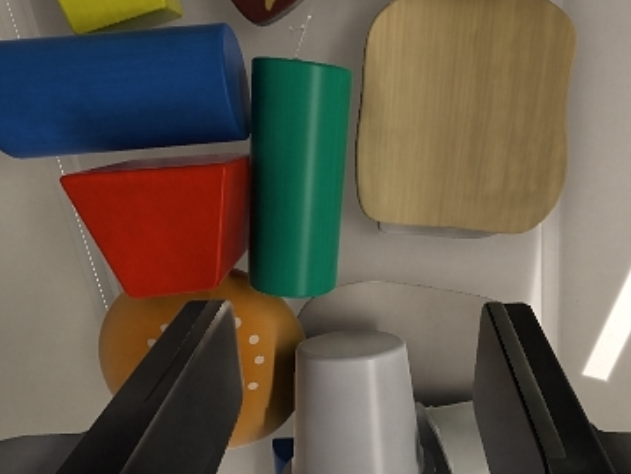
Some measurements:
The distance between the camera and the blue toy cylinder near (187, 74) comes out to 0.135 m.
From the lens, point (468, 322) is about 0.173 m away.
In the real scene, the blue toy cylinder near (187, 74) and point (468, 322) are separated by 0.115 m, point to point.
